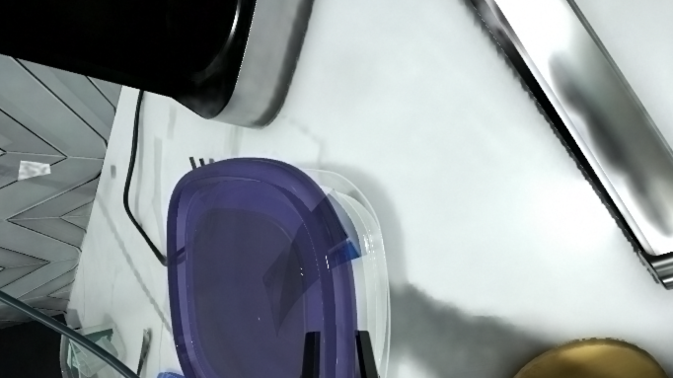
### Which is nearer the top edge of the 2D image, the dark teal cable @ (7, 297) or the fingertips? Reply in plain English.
The dark teal cable @ (7, 297) is nearer the top of the 2D image than the fingertips.

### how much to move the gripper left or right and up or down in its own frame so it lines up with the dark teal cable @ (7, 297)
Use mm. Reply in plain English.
The alignment correction needed for the dark teal cable @ (7, 297) in the gripper's frame is 341 mm to the left and 88 mm down.

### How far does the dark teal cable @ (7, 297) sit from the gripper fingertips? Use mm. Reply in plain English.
Distance from the claw tips to the dark teal cable @ (7, 297) is estimated at 387 mm.

